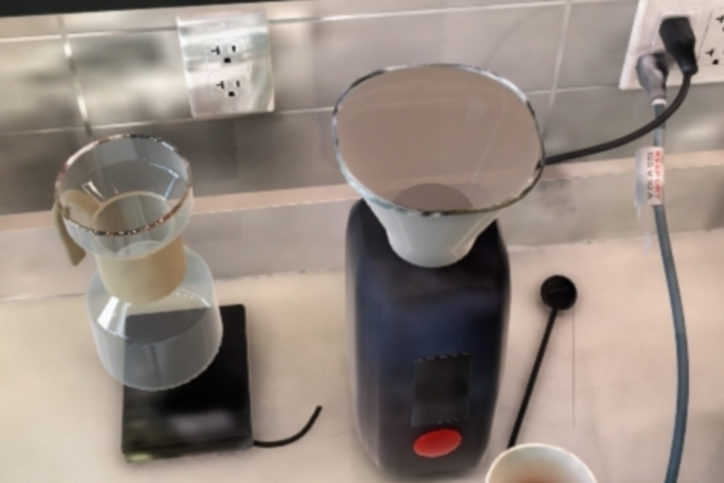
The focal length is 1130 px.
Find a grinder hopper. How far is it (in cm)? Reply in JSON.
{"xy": [484, 142], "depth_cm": 77.8}
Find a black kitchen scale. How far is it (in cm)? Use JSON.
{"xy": [217, 393], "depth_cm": 99.7}
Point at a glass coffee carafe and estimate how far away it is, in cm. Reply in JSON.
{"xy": [156, 321], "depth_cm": 93.7}
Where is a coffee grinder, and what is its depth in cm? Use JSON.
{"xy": [407, 370], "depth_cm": 86.1}
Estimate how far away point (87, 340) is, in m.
1.06
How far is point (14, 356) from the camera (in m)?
1.04
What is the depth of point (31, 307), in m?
1.08
